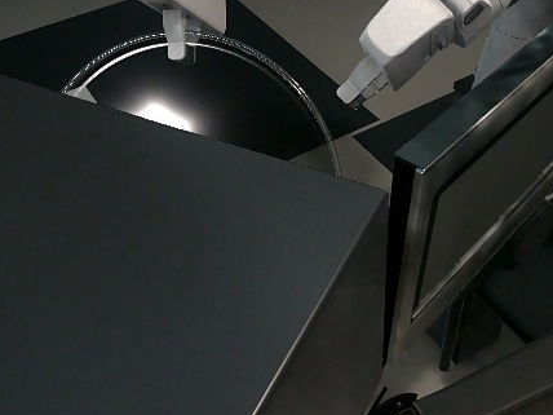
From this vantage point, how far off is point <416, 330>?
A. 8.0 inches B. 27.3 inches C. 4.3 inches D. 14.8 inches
B.
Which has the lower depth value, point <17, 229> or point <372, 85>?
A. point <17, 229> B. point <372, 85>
A.
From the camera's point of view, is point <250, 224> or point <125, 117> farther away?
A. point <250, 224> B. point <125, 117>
B.
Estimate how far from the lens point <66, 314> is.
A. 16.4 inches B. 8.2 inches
A.
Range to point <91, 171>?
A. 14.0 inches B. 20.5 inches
B.
